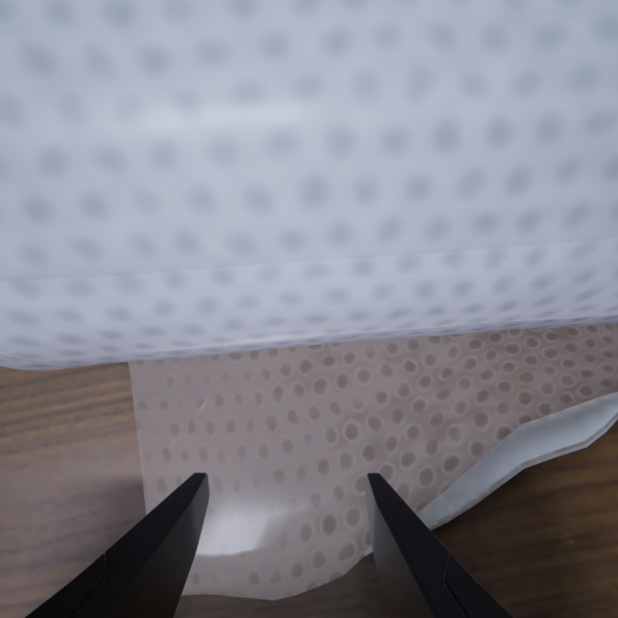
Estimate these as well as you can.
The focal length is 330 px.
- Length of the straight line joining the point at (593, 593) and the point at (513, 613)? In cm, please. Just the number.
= 3.1
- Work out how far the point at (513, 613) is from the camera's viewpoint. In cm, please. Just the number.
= 11.8
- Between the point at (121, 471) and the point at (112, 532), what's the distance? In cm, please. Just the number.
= 2.2
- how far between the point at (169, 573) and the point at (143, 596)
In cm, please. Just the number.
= 1.1
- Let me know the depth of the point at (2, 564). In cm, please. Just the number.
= 12.4
